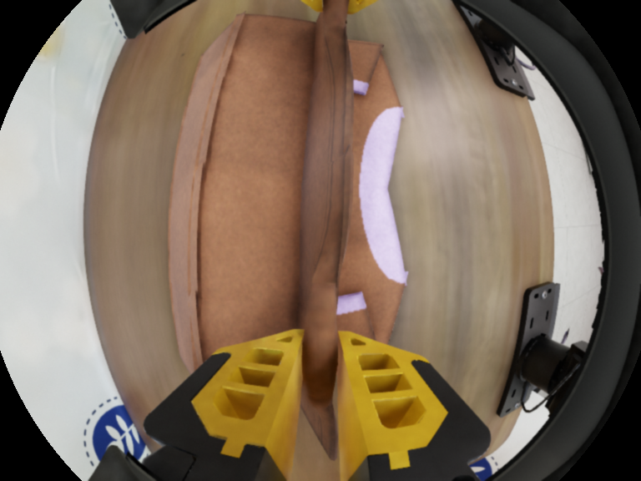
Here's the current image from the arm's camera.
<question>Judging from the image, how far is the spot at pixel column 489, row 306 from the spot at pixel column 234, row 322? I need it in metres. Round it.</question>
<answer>It's about 0.25 m.</answer>
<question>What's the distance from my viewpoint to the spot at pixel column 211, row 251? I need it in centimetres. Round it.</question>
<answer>Roughly 13 cm.</answer>
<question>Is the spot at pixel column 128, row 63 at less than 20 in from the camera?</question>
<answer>Yes</answer>
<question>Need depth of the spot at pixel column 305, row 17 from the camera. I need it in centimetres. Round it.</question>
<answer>I'd estimate 18 cm.</answer>
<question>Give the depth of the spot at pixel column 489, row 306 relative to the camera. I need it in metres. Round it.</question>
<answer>I'd say 0.20 m.</answer>
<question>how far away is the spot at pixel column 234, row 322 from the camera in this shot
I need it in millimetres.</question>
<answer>About 139 mm.</answer>
